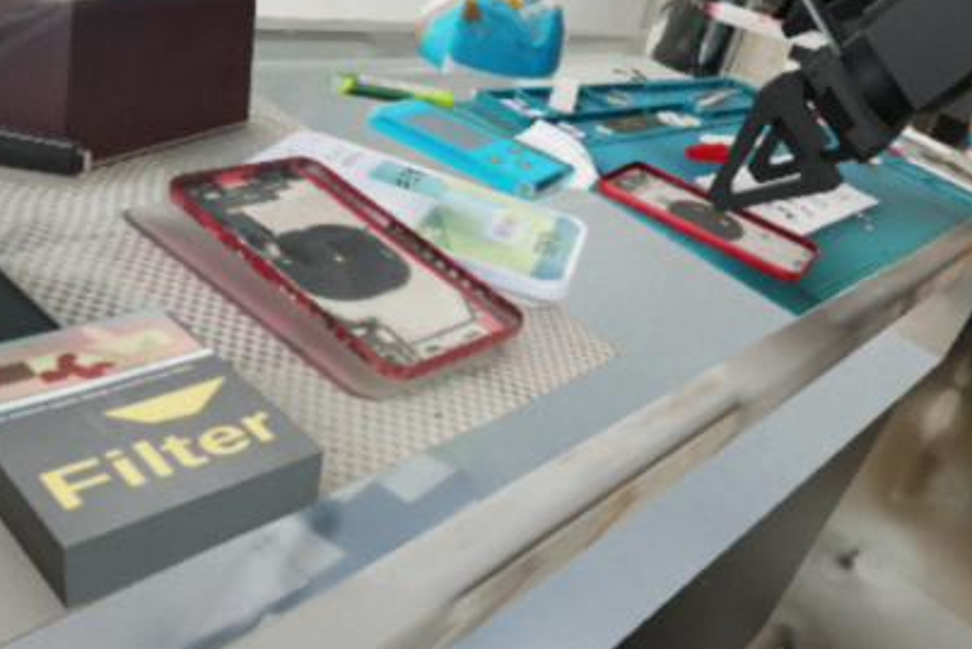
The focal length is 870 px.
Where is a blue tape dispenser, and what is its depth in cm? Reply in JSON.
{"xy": [447, 34], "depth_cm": 65.7}
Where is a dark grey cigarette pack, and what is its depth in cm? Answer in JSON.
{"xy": [141, 462], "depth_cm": 23.4}
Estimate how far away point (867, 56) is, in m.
0.470
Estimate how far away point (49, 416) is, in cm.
23.7
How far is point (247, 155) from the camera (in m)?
0.456
